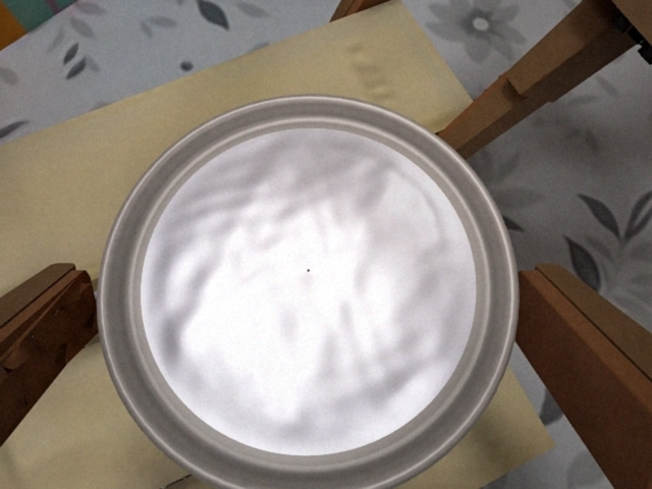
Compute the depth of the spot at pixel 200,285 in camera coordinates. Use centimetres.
approximately 6.2 cm
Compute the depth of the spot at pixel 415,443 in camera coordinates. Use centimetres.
approximately 5.5 cm
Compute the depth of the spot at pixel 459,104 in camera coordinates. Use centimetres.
approximately 12.5 cm
